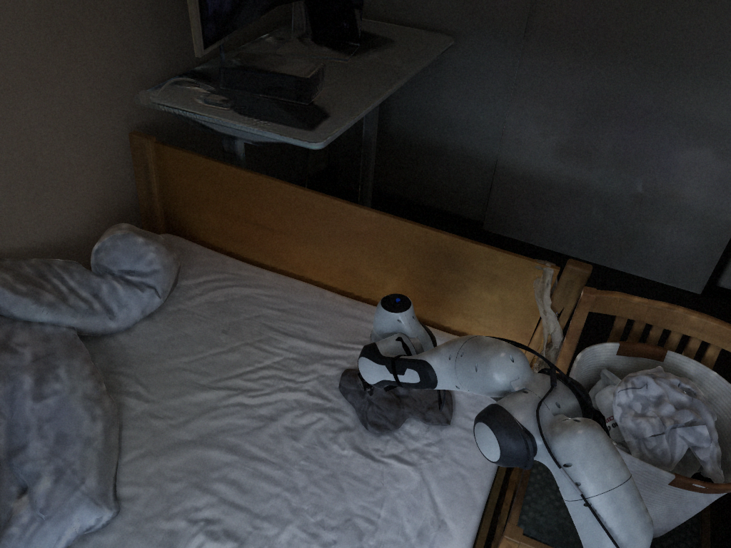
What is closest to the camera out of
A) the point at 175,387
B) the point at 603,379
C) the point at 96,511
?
the point at 96,511

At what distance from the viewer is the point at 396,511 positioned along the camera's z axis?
1531 mm

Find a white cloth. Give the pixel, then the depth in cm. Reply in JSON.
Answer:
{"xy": [647, 423], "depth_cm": 137.6}

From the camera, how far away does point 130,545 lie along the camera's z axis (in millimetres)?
1423

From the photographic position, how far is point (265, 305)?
6.854 feet

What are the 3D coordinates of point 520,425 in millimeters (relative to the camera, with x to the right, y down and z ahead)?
(247, 243, 992)

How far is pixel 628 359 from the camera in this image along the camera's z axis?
1.58 meters

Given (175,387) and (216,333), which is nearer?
(175,387)

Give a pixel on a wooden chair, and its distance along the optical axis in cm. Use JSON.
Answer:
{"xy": [682, 320], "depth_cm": 157.9}

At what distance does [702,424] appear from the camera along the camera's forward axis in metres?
1.37

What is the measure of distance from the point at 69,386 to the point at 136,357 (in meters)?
0.27

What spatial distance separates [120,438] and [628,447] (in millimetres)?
1268

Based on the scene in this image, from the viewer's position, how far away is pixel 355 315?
6.824 ft

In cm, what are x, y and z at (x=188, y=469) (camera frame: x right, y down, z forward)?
(-45.3, 50.0, 158.5)

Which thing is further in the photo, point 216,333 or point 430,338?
point 216,333

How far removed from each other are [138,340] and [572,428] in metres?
1.40

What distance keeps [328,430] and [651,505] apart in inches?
31.93

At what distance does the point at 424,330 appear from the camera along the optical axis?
138.7cm

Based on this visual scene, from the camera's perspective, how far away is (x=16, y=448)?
1479 mm
